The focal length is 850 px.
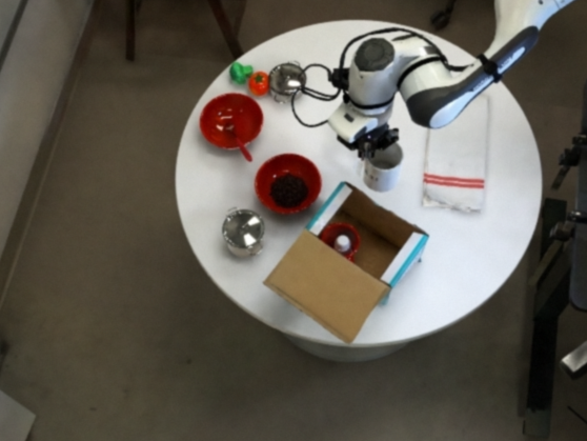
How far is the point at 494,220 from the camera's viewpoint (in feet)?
6.763

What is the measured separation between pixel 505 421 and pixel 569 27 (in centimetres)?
150.2

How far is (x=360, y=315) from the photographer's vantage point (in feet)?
5.940

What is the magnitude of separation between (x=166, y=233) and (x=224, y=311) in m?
0.348

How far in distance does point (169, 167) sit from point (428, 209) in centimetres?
120.1

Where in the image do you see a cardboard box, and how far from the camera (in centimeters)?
[339,311], 181.7 centimeters

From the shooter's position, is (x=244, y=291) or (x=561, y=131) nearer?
(x=244, y=291)

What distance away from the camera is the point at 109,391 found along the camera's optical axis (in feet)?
8.743

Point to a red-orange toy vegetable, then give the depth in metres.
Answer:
(256,82), 2.201 metres

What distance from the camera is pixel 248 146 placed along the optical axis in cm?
217.3

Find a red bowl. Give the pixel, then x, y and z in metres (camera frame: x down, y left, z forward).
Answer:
[249, 122], at (-0.251, 0.112, 2.191)

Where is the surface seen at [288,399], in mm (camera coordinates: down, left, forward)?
(552, 15, 2633)

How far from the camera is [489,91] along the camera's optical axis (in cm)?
221.4

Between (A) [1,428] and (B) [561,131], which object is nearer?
(A) [1,428]

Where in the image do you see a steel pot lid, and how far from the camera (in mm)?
[250, 224], 2003 mm

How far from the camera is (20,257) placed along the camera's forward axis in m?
2.870

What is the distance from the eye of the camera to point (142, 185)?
2.967 m

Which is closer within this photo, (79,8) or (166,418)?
(166,418)

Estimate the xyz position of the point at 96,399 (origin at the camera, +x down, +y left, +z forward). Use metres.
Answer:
(0.558, 0.615, 2.655)

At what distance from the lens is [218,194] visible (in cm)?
212.0

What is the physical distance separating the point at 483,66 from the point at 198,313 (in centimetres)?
153.8
